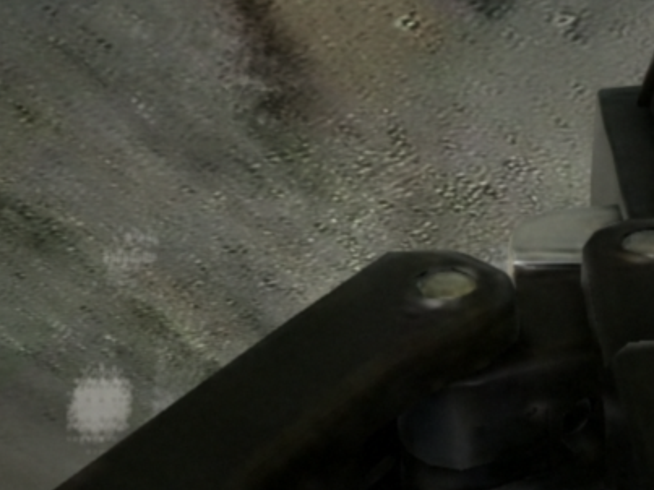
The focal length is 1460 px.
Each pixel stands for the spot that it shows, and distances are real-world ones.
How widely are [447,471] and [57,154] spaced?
22.5 centimetres

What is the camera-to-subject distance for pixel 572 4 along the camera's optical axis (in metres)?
0.29

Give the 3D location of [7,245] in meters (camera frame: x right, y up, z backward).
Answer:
(-0.080, 0.000, -0.373)

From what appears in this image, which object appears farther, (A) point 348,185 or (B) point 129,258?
(B) point 129,258

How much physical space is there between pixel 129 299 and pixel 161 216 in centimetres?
4.7

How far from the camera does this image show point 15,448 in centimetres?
49.7

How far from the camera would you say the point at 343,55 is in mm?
302

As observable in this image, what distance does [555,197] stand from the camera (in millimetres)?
352

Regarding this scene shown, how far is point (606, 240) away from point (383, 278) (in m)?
0.02

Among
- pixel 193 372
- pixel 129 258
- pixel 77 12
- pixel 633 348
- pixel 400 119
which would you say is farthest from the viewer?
pixel 193 372

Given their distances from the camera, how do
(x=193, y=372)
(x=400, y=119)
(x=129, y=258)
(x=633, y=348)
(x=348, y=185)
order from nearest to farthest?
1. (x=633, y=348)
2. (x=400, y=119)
3. (x=348, y=185)
4. (x=129, y=258)
5. (x=193, y=372)

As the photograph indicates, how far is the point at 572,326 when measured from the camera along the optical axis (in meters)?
0.12

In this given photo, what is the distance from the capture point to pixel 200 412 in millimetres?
106

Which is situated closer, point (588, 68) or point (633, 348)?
point (633, 348)

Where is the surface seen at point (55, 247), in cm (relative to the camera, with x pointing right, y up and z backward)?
(-6.8, -0.1, -37.4)

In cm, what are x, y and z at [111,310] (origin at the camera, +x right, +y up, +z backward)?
(-5.9, -1.8, -40.6)

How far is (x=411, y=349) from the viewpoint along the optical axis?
11.3 cm

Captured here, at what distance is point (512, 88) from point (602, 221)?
0.572 ft

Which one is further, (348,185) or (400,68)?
(348,185)

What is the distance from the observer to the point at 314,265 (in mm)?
383

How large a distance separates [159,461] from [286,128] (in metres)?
0.23

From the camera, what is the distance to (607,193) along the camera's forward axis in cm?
15.4

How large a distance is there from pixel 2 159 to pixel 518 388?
237 millimetres
